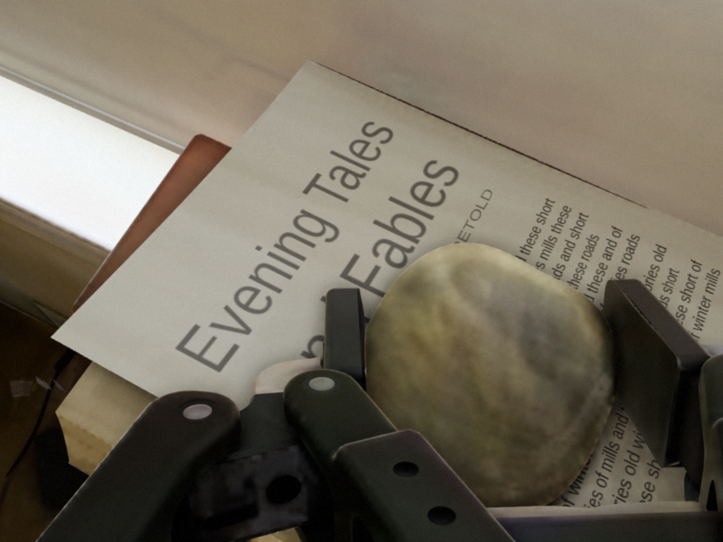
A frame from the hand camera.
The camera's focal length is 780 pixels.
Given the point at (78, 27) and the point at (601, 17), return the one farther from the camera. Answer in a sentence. The point at (78, 27) is the more distant one.
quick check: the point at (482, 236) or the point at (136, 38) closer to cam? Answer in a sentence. The point at (482, 236) sits closer.
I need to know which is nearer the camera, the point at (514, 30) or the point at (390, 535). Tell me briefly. Closer: the point at (390, 535)
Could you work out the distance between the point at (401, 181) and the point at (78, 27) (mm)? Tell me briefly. ~172 millimeters
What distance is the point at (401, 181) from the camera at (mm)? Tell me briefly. 200 millimeters.
